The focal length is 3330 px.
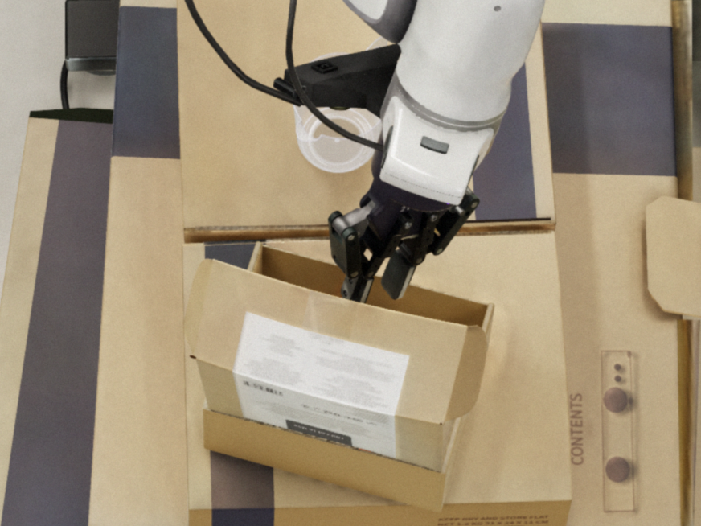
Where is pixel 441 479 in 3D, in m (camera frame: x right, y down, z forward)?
(0.072, 0.172, 2.643)

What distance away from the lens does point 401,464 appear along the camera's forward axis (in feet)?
8.658

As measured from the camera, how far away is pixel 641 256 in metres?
2.931

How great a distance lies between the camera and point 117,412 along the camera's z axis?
285.7 centimetres

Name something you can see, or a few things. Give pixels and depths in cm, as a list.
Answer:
- small brown cardboard box [318,348]: 247.9 cm

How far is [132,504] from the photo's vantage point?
111.09 inches

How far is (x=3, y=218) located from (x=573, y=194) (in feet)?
2.803

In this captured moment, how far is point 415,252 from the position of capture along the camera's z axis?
101.96 inches

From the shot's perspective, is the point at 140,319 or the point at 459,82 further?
the point at 140,319

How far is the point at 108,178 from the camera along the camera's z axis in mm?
3243

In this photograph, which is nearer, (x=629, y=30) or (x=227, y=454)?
(x=227, y=454)

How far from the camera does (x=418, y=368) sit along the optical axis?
2.472 metres

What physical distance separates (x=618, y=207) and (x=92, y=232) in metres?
0.557

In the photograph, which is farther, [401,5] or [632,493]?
[632,493]

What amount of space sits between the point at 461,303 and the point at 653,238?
0.909ft

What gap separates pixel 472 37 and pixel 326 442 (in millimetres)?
407

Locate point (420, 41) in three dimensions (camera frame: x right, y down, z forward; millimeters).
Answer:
(51, -161, 2425)

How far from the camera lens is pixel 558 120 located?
2.985 m
